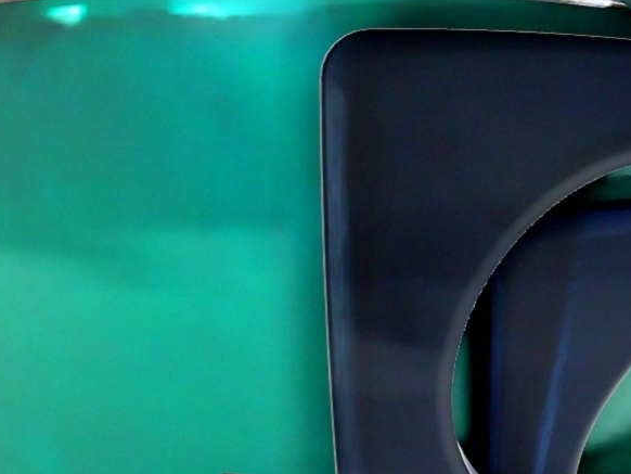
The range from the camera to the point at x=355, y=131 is 18.8 centimeters.
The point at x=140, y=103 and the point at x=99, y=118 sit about 2.0 centimeters from each other.
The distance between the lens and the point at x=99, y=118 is 21.5 centimeters.
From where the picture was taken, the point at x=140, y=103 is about 21.3 centimeters away.
